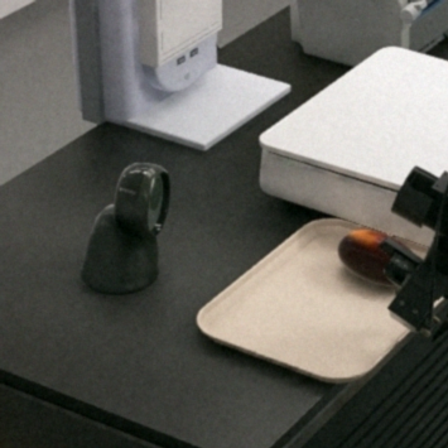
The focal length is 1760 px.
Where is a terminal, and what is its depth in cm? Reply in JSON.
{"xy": [145, 72], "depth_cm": 264.7}
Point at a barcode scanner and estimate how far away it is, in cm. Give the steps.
Location: (115, 258)
Opposite edges: (116, 295), (136, 162)
Size in the image = sqrt((136 - 116)^2 + (295 - 162)^2) = 134 px
Physical size ≈ 17.3 cm
Depth = focal length * physical size / size in the image = 1760 * 17.3 / 134 = 227.2 cm
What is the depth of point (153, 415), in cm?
207.1
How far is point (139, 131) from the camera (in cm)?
266.4
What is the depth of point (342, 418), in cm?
218.7
